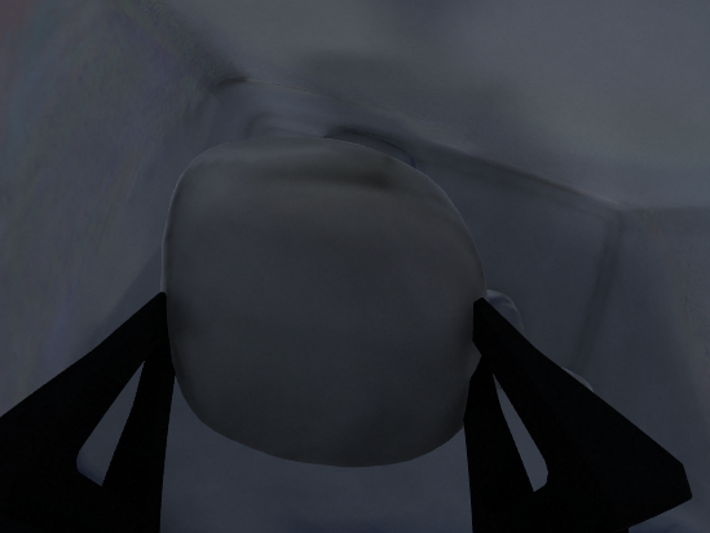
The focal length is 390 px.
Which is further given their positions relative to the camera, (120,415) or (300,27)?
(120,415)

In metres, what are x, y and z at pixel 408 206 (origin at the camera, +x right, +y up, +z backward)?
(0.013, 0.015, -0.094)

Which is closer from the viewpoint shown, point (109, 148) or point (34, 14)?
point (34, 14)

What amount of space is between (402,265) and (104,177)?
141mm

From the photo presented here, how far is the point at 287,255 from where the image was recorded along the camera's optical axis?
9.4 cm

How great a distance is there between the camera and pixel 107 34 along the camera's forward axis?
119mm

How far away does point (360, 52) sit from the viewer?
0.188m

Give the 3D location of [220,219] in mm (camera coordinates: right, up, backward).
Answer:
(-34, 12, -96)

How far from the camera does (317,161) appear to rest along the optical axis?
0.319 ft

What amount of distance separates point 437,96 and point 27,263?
0.758 ft

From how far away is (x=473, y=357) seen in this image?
0.328 feet

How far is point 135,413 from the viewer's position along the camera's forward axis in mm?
94

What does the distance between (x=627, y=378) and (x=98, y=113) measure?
464 millimetres

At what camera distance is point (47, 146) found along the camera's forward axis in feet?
0.349

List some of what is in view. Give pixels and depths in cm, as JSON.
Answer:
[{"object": "wrapped rice packet", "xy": [365, 312], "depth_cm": 9.4}]

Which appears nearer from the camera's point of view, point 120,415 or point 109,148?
point 109,148

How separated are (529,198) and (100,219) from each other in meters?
0.376

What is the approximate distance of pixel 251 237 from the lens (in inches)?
3.74
